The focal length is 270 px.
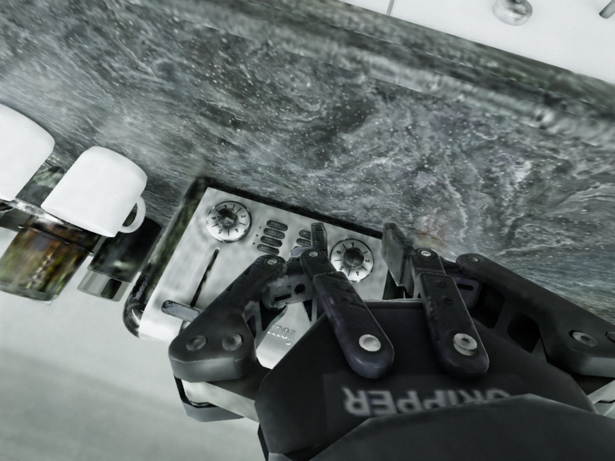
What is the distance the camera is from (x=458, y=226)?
0.854 ft

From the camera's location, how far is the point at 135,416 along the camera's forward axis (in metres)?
0.576

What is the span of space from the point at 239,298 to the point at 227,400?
0.031 metres

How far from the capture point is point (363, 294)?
281 millimetres

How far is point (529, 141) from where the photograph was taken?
15.9 cm

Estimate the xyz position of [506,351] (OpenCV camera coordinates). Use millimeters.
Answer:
(57, 34, 77)

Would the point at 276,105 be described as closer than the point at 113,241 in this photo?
Yes

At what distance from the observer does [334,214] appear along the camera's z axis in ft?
1.027

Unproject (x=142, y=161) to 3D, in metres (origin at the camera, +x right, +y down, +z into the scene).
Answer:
(-0.207, -0.086, 0.338)

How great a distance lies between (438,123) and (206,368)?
0.576 feet

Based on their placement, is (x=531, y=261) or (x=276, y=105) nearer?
(x=276, y=105)

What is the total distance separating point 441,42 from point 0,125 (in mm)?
441

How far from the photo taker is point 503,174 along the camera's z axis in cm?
18.6

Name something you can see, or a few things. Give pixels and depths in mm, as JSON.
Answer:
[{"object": "black cylindrical container", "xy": [123, 256], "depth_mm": 536}, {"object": "white mug", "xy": [80, 200], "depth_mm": 301}]

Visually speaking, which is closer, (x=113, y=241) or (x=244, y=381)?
(x=244, y=381)

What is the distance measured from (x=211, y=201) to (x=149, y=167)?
11.1 centimetres

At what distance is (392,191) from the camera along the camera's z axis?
242 millimetres

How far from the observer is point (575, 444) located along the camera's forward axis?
33 mm
